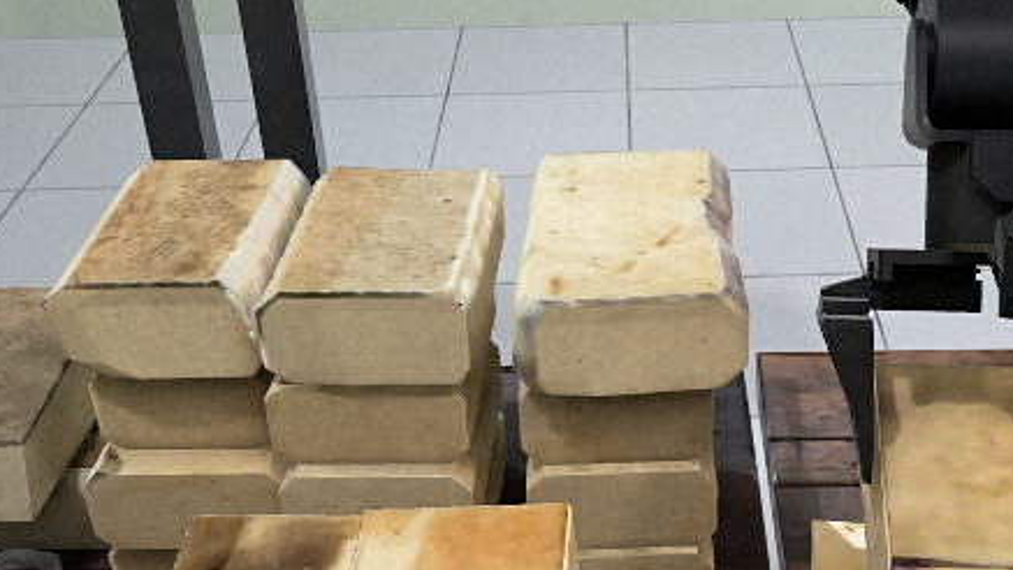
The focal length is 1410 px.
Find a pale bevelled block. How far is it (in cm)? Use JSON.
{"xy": [631, 262], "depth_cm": 65.4}
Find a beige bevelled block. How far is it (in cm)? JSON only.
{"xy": [351, 290], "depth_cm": 63.5}
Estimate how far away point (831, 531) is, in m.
0.712
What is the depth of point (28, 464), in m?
0.712
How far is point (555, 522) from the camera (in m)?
0.574
